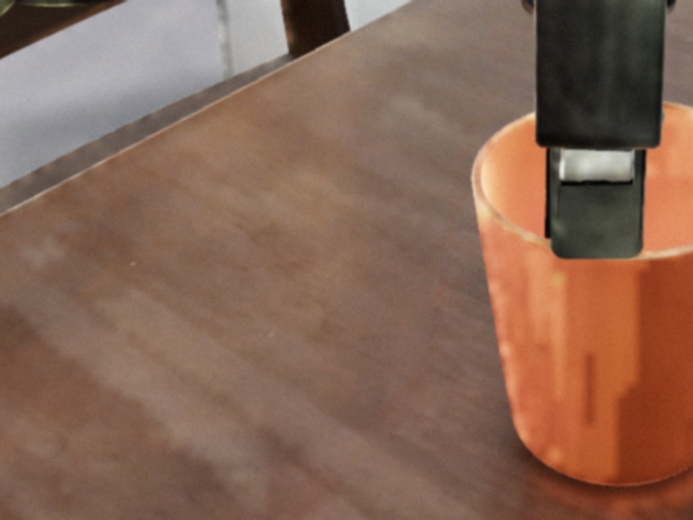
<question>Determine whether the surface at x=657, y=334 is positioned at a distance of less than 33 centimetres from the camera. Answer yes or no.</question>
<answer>No</answer>
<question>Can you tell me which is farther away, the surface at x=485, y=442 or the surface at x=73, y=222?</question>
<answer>The surface at x=73, y=222</answer>
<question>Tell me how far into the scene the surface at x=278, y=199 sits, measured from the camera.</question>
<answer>67.7 centimetres</answer>
